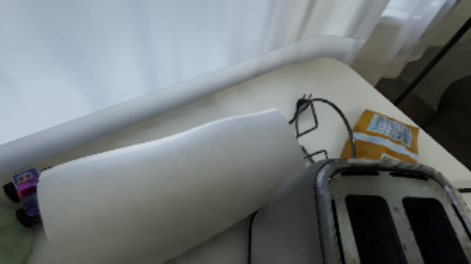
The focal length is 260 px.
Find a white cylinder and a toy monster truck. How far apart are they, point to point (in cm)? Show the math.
White cylinder: at (144, 198), depth ~ 25.6 cm
Toy monster truck: at (24, 188), depth ~ 29.9 cm
Gap in the image plane ~ 15.4 cm
Depth gap = 29.9 - 25.6 = 4.3 cm
Straight-line distance = sqrt(gap in the image plane**2 + depth gap**2) = sqrt(15.4**2 + 4.3**2) = 16.0 cm
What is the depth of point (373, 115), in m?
0.476
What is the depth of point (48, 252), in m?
0.311
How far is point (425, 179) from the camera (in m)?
0.222
